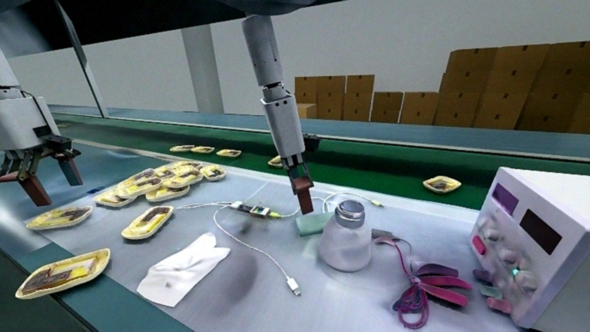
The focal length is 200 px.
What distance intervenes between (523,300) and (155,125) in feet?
6.04

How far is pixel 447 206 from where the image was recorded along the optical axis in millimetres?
457

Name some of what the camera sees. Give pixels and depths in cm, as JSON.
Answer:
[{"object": "white cloth", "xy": [169, 281], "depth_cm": 29.6}, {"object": "cream rounded tray", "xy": [57, 216], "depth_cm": 43.5}, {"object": "white rounded bottle", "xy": [346, 235], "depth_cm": 29.8}]

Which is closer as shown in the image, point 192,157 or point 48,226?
point 48,226

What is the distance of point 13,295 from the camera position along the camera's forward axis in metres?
1.07

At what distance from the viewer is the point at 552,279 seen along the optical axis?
0.20 meters

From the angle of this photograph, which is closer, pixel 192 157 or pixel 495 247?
pixel 495 247

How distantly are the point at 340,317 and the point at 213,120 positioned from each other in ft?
5.14

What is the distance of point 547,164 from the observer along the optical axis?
67.9 centimetres

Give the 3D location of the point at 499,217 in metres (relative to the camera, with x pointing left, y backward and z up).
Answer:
(-0.293, -0.283, -0.074)

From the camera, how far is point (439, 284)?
0.928 ft

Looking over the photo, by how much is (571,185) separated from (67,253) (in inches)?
30.64

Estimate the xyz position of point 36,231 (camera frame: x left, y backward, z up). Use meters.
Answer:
(0.546, -0.417, -0.139)

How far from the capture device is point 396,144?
0.90 m

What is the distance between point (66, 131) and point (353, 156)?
1.88m

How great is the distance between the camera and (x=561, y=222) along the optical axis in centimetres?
19.7

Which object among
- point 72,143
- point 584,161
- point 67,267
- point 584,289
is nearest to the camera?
point 584,289

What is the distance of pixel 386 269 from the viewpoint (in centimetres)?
31.4
